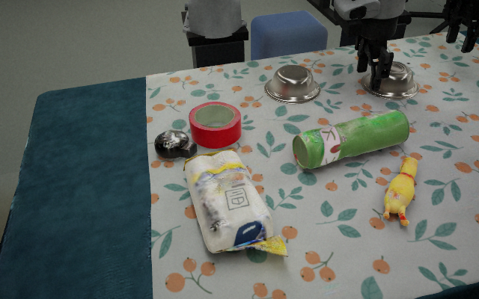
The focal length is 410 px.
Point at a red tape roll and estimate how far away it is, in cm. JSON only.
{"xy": [214, 137], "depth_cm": 76.9}
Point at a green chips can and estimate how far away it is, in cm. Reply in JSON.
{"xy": [341, 143], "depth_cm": 71.1}
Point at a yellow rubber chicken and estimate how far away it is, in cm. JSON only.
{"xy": [393, 204], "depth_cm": 63.6}
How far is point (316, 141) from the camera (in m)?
0.700
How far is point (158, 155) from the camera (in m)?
0.768
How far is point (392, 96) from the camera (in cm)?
91.4
